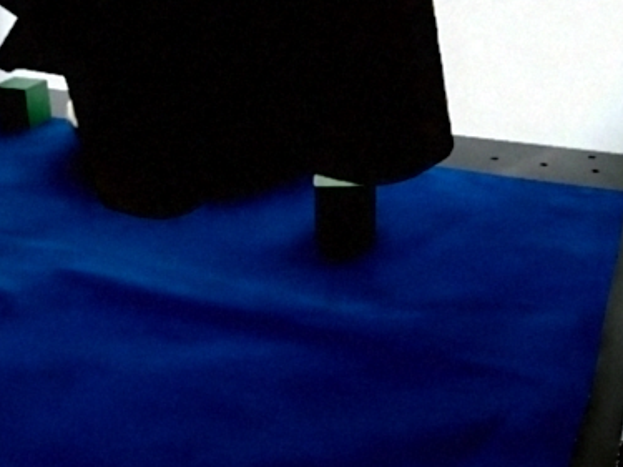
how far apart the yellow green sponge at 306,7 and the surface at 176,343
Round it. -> 18 cm
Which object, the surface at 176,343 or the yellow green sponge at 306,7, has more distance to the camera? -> The surface at 176,343
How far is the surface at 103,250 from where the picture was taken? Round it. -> 46 cm
